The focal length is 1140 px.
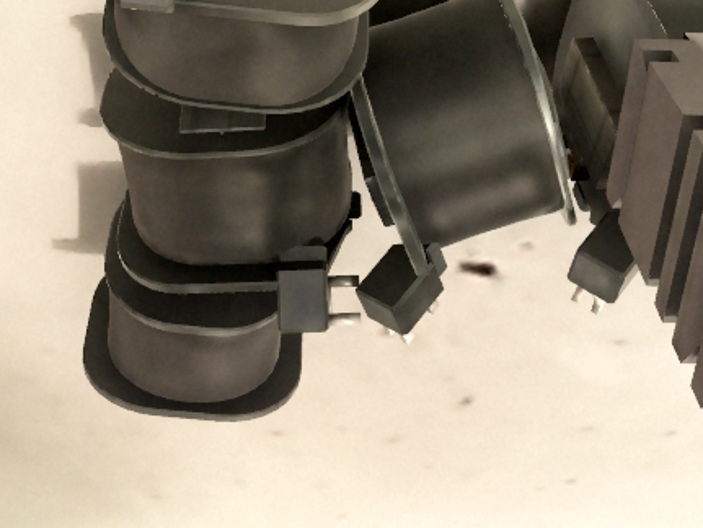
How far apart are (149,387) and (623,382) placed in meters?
0.099

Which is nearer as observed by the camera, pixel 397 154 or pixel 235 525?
pixel 397 154

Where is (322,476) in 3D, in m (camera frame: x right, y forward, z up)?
(-0.007, 0.253, -0.047)

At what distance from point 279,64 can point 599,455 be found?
5.98 inches

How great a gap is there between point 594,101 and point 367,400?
10.4 cm

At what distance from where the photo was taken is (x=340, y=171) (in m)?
0.144

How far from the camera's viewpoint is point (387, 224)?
0.474 ft

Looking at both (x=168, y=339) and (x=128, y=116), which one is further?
(x=168, y=339)

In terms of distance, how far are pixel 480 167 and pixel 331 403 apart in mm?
105

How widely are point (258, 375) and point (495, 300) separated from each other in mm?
51

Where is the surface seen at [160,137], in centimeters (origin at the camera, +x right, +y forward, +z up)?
(-2.3, 13.5, 1.5)

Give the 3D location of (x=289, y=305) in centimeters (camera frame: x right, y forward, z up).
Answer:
(-0.8, 14.2, -0.5)

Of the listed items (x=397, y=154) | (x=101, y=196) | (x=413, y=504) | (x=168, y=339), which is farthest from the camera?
(x=413, y=504)

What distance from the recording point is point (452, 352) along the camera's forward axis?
0.707 ft

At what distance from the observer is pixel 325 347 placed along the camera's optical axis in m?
0.214

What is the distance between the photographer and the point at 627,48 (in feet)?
0.442

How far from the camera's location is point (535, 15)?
15.3cm

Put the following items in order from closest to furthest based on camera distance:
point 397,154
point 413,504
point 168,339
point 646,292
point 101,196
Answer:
point 397,154
point 168,339
point 101,196
point 646,292
point 413,504

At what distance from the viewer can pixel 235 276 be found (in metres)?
0.143

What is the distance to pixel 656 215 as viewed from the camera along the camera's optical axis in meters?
0.072

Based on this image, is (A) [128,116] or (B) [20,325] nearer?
(A) [128,116]

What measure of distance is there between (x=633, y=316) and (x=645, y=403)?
30 millimetres

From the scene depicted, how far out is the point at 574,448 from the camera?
0.244 metres
